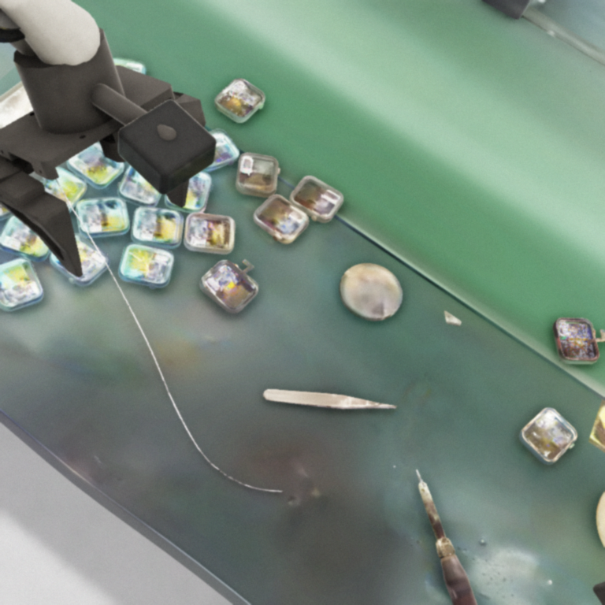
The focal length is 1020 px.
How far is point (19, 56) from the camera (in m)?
0.611
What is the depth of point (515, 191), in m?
0.988
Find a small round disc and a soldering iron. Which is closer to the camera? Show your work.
Small round disc: pixel (364, 281), depth ≈ 89.7 cm
Soldering iron: pixel (458, 588), depth ≈ 76.4 cm
Comparison: 76.4 < 89.7
Answer: soldering iron
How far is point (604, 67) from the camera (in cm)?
109.3
